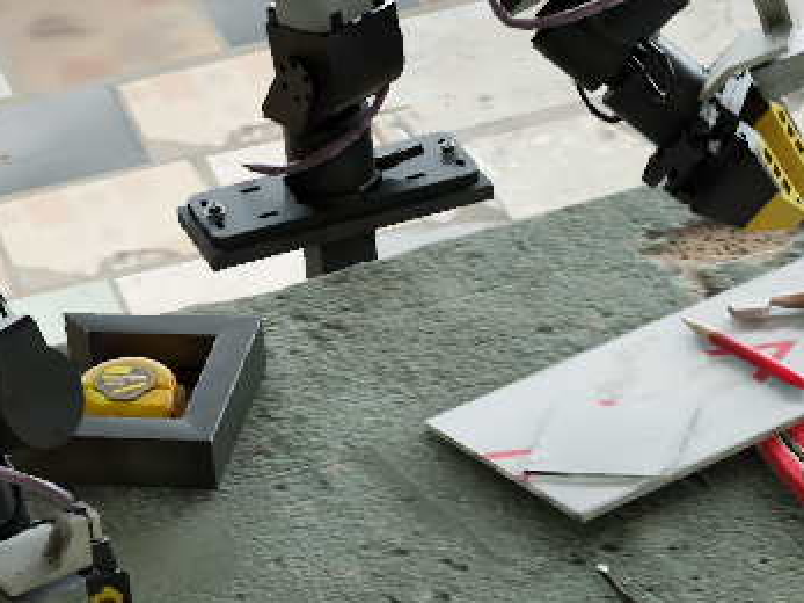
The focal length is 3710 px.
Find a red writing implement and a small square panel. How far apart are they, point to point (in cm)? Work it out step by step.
Red writing implement: pixel (724, 344), depth ≈ 236.6 cm
Small square panel: pixel (636, 437), depth ≈ 228.3 cm
Difference across the image ≈ 8.7 cm
Depth difference = 236.6 - 228.3 = 8.3 cm
Total distance = √(difference across the image² + depth difference²) = √(8.7² + 8.3²) = 12.0 cm
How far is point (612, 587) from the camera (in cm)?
217.2
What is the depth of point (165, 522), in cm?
228.8
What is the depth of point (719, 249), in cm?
251.1
